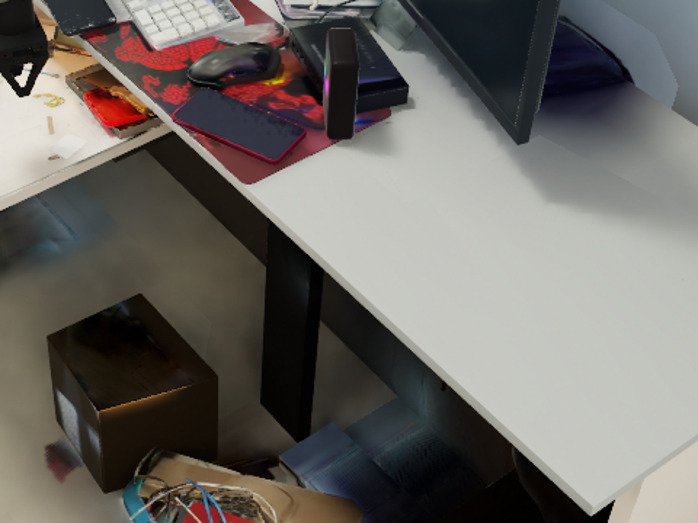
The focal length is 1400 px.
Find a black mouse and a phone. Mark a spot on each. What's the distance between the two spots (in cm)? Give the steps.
Black mouse: at (262, 60), depth: about 177.8 cm
Phone: at (278, 140), depth: about 169.0 cm
Difference in the image plane: about 10.5 cm
Depth difference = 177.8 - 169.0 = 8.8 cm
Distance = sqrt(difference in the image plane^2 + depth difference^2) = sqrt(10.5^2 + 8.8^2) = 13.7 cm
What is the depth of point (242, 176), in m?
1.653
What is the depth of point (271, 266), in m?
2.333
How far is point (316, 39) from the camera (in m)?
1.807
